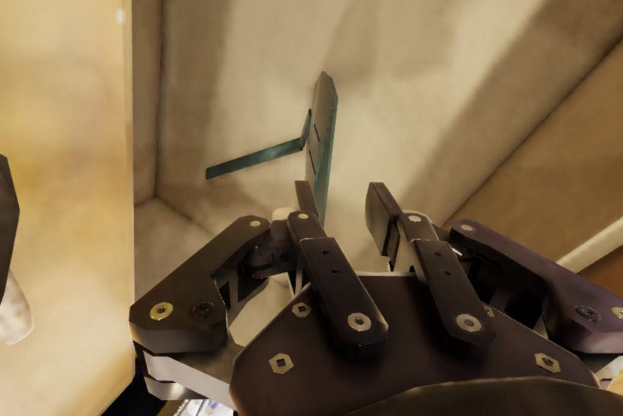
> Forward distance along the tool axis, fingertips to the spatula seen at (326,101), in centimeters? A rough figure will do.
13 centimeters
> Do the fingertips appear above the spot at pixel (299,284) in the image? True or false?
True
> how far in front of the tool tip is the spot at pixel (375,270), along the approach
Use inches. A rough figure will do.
7 inches
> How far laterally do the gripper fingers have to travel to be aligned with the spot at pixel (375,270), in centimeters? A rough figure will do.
9 centimeters to the right
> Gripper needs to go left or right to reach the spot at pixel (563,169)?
Right
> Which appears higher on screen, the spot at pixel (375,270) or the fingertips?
The fingertips
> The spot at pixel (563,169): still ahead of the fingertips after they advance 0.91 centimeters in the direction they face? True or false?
True
